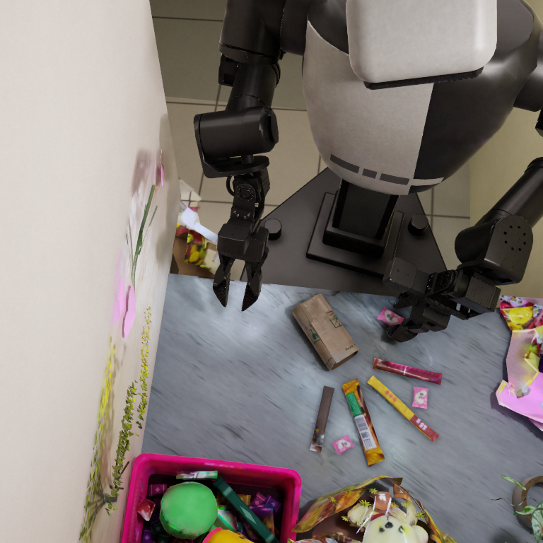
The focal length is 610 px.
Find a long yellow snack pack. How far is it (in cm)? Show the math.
Position in the image: (423, 430)
Edge pixels: (370, 379), (436, 439)
Size in the image = √((436 − 370)² + (439 − 379)²) = 89 px
Physical size ≈ 16.9 cm
Depth = focal length × physical size ÷ size in the image = 610 × 16.9 ÷ 89 = 115.8 cm
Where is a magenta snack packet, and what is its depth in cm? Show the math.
Position in the image: (415, 371)
Edge pixels: (373, 363), (441, 379)
Size in the image = √((441 − 373)² + (379 − 363)²) = 70 px
Physical size ≈ 13.9 cm
Depth = focal length × physical size ÷ size in the image = 610 × 13.9 ÷ 70 = 121.1 cm
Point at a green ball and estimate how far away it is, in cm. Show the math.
Position in the image: (182, 507)
Edge pixels: (161, 507), (217, 512)
Size in the image = √((217 − 161)² + (512 − 507)²) = 56 px
Physical size ≈ 9.8 cm
Depth = focal length × physical size ÷ size in the image = 610 × 9.8 ÷ 56 = 106.8 cm
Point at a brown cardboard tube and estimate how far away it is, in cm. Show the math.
Position in the image: (334, 341)
Edge pixels: (305, 301), (345, 361)
Size in the image = √((345 − 305)² + (361 − 301)²) = 72 px
Physical size ≈ 14.7 cm
Depth = focal length × physical size ÷ size in the image = 610 × 14.7 ÷ 72 = 124.5 cm
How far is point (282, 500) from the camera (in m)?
1.119
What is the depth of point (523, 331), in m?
1.238
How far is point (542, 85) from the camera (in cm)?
77.3
